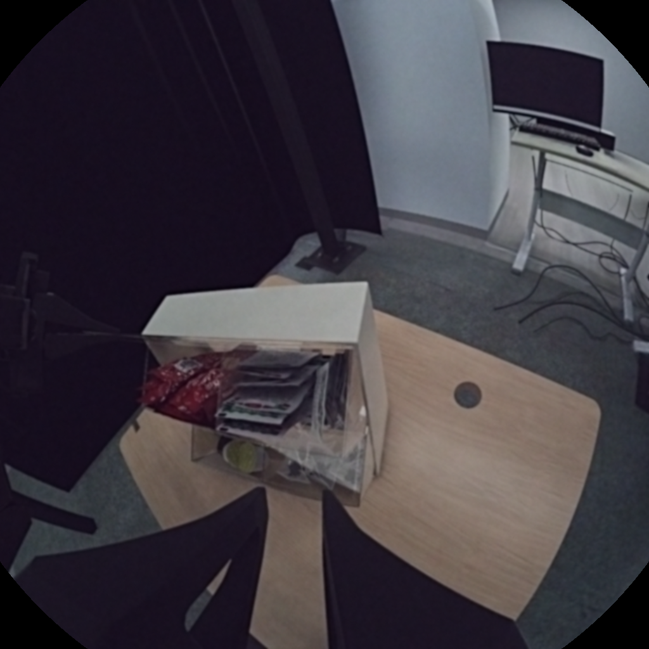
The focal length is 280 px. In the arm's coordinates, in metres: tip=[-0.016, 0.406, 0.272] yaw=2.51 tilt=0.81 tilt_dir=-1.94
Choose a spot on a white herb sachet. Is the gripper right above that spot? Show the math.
White herb sachet: at (282, 409)
Spot straight below the gripper: (376, 513)
Gap right in the image ≈ -0.058 m
Gap up in the image ≈ 0.088 m
Image right, in the arm's axes = (cos(yaw), sin(yaw)) = (cos(2.51), sin(2.51)) = (-0.807, 0.590)
Image up, in the arm's axes = (-sin(yaw), cos(yaw)) = (-0.590, -0.807)
Move = gap right × image right + gap up × image up = -0.058 × (-0.807, 0.590) + 0.088 × (-0.590, -0.807) = (-0.005, -0.105) m
New position = tip + move = (-0.016, 0.406) + (-0.005, -0.105) = (-0.021, 0.301) m
Distance to move = √((-0.005)² + (-0.105)²) = 0.105 m
Lined up (within 0.02 m)? 0.105 ≥ 0.02, so no
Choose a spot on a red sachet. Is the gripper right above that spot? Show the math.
Red sachet: at (179, 374)
Spot straight below the gripper: (376, 513)
Gap right in the image ≈ -0.192 m
Gap up in the image ≈ 0.135 m
Image right, in the arm's axes = (cos(yaw), sin(yaw)) = (cos(2.51), sin(2.51)) = (-0.807, 0.590)
Image up, in the arm's axes = (-sin(yaw), cos(yaw)) = (-0.590, -0.807)
Move = gap right × image right + gap up × image up = -0.192 × (-0.807, 0.590) + 0.135 × (-0.590, -0.807) = (0.075, -0.222) m
New position = tip + move = (-0.016, 0.406) + (0.075, -0.222) = (0.059, 0.184) m
Distance to move = √(0.075² + (-0.222)²) = 0.234 m
Lined up (within 0.02 m)? 0.234 ≥ 0.02, so no
